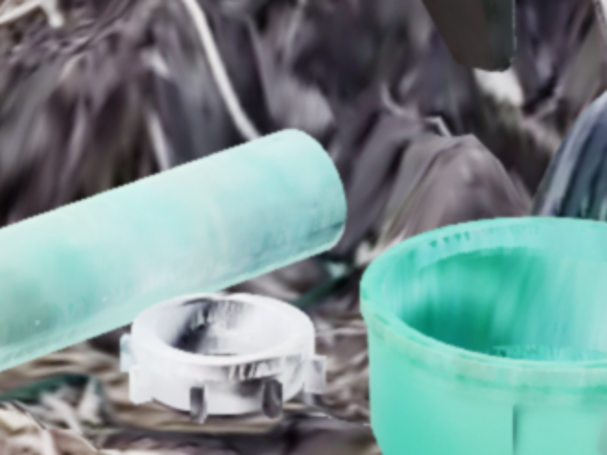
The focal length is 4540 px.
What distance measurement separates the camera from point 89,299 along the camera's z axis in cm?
87.8

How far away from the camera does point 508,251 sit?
851mm

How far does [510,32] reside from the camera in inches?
22.79

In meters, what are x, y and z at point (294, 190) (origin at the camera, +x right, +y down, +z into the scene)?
(-0.002, -0.007, 0.909)

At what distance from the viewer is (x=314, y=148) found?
91.6cm

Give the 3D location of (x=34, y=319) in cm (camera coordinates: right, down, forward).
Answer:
(-5.2, 1.8, 87.0)

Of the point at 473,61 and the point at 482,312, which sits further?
the point at 482,312

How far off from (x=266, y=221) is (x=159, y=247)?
0.027m

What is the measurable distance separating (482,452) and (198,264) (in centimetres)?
11.2

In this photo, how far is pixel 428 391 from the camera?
31.61 inches

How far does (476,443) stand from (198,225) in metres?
0.113

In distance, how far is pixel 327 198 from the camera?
91.3 cm

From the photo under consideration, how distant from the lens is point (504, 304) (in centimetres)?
85.5

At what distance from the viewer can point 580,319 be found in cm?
85.6

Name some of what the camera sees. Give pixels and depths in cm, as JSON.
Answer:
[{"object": "white grip ring", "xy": [179, 321], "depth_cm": 88.7}]

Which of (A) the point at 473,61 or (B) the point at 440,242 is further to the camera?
(B) the point at 440,242

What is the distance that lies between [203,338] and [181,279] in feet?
0.041
